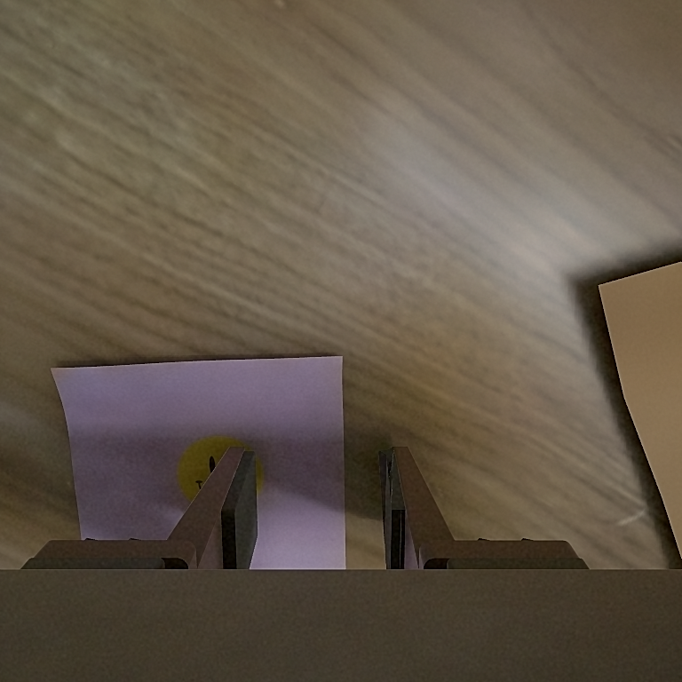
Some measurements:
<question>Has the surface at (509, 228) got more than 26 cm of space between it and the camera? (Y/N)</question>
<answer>N</answer>
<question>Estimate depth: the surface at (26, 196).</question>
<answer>17.0 cm</answer>
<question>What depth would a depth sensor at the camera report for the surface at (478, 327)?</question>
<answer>17.8 cm</answer>
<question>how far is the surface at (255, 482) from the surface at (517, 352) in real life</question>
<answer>8.0 cm</answer>
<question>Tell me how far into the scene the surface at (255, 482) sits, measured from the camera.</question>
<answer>17.7 cm</answer>
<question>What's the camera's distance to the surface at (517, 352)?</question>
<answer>18.0 cm</answer>
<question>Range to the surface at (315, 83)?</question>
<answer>16.4 cm</answer>
